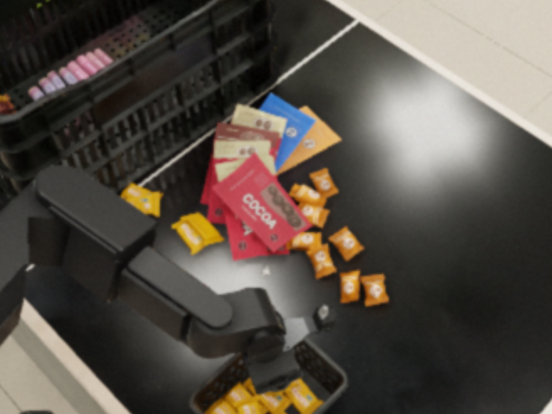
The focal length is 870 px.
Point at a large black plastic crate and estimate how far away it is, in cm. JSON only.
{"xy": [5, 147], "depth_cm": 132.6}
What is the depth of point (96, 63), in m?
1.733
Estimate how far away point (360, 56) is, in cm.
177.3
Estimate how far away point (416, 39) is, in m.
2.923
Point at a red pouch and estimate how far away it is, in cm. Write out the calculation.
Position in the image: (281, 214)
Edge pixels: (234, 170), (288, 240)
Apparent size = √((288 − 234)² + (240 − 170)²) = 88 px
True size ≈ 15.4 cm
Distance = focal length × true size ÷ apparent size = 870 × 15.4 ÷ 88 = 152.2 cm
